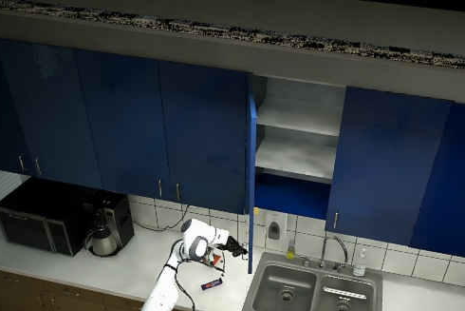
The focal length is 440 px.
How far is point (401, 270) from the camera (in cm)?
297.7
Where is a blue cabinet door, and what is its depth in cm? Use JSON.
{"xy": [252, 132], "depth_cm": 170.3}
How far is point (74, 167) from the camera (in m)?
2.583
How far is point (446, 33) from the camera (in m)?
1.778
